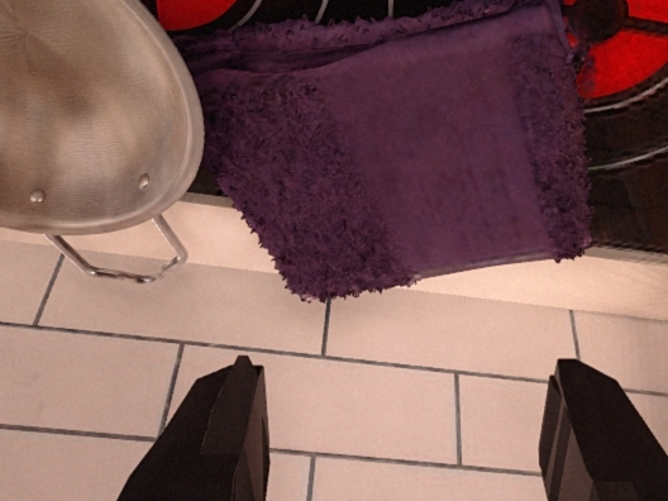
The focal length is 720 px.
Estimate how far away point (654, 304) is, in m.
0.290
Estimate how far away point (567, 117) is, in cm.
18.5
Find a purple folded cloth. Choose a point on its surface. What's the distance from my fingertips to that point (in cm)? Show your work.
Where the fingertips would meet: at (406, 405), depth ~ 13.4 cm
Purple folded cloth: at (327, 123), depth ~ 18.8 cm
Forward = object depth - fingertip depth = 18.8 - 13.4 = 5.4 cm
Right of the fingertips ~ -2.1 cm
Down from the fingertips ~ -6.5 cm
Total distance = sqrt(forward**2 + right**2 + down**2) = sqrt(5.4**2 + (-2.1)**2 + (-6.5)**2) = 8.7 cm
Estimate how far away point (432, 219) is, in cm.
21.6
